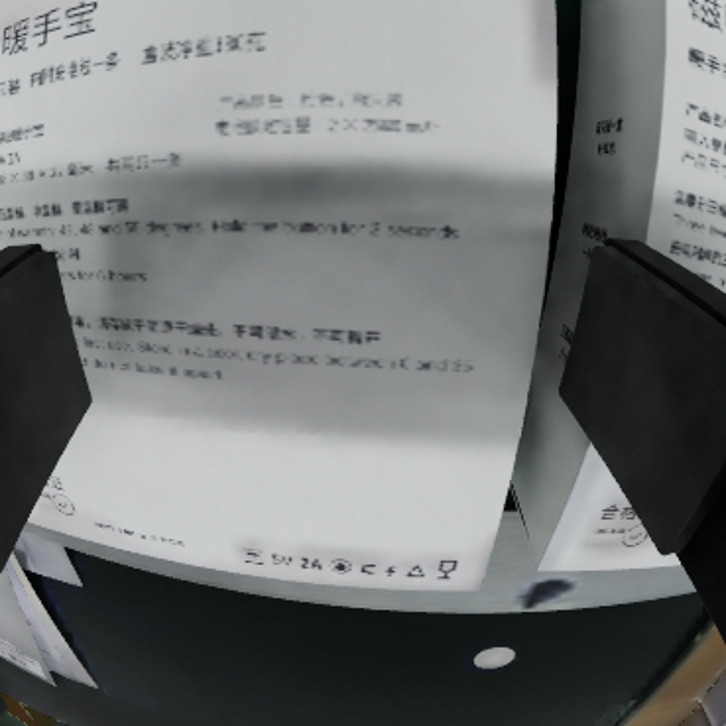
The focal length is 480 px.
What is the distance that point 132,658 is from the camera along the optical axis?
20.1 centimetres

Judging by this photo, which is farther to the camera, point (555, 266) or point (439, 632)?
point (439, 632)

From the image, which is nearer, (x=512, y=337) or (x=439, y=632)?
(x=512, y=337)

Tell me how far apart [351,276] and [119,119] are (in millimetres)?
47

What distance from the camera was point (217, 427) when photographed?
0.085m

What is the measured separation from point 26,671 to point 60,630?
11.6cm

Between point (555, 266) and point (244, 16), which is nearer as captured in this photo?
point (244, 16)

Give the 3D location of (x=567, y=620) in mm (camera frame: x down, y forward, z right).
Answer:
(107, 167, 85)

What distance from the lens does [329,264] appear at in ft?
0.238

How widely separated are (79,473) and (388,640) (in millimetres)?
141

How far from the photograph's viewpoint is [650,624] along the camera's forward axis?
0.557 ft

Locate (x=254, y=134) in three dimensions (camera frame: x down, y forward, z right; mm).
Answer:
(-34, 65, -16)

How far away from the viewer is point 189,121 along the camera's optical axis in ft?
0.212

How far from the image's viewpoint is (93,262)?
74 mm

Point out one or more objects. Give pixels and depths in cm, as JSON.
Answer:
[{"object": "small white box", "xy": [284, 272], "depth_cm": 7.3}]

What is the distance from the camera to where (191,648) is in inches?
7.45

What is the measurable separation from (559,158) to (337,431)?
82 millimetres

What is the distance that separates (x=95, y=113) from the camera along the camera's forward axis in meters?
0.064
